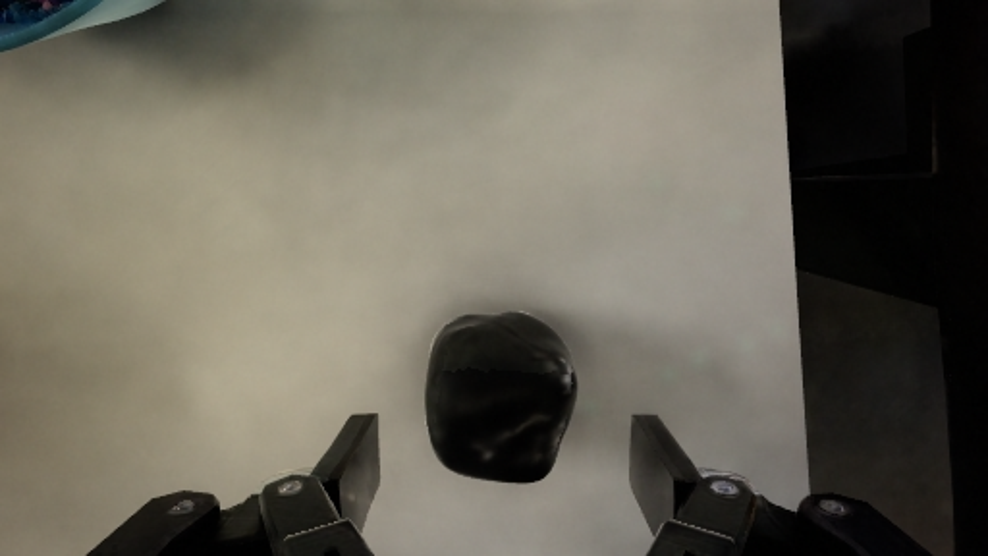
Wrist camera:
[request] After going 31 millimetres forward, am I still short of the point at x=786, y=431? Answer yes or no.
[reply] Yes.
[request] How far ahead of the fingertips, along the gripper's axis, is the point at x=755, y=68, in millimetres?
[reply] 57 millimetres.
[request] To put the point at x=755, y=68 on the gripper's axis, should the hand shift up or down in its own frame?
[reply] Up.
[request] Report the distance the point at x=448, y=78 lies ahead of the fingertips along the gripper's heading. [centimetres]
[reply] 5.8 centimetres.
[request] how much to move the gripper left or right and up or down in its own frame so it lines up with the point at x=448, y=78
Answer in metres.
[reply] 0.019 metres left, then 0.113 metres up.
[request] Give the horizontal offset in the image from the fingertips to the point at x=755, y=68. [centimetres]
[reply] 9.4 centimetres right.
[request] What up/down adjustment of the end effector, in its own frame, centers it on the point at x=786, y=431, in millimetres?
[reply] 25 millimetres down.
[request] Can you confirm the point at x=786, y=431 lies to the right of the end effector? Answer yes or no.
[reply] Yes.
